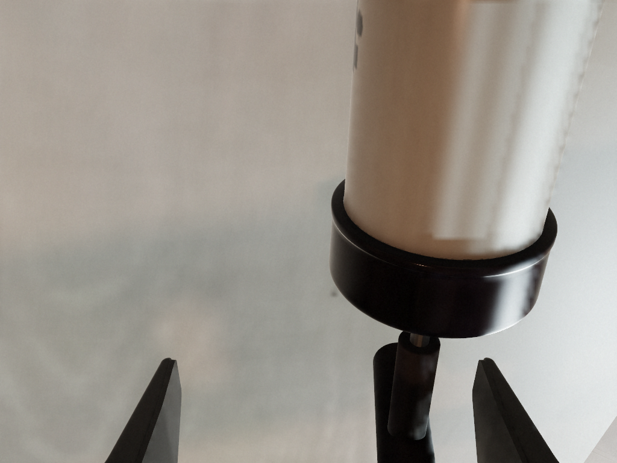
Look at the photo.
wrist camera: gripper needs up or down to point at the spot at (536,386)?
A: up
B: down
B: down
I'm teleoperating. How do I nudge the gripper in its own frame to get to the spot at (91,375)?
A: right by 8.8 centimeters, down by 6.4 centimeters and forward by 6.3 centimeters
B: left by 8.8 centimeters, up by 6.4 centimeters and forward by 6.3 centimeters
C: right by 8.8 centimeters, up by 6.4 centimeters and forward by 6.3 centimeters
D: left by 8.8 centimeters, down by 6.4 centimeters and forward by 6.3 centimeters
D: left by 8.8 centimeters, down by 6.4 centimeters and forward by 6.3 centimeters
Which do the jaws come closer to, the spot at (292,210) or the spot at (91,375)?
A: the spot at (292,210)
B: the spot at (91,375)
A: the spot at (292,210)
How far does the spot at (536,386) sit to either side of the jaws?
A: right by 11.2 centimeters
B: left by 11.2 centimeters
A: right by 11.2 centimeters
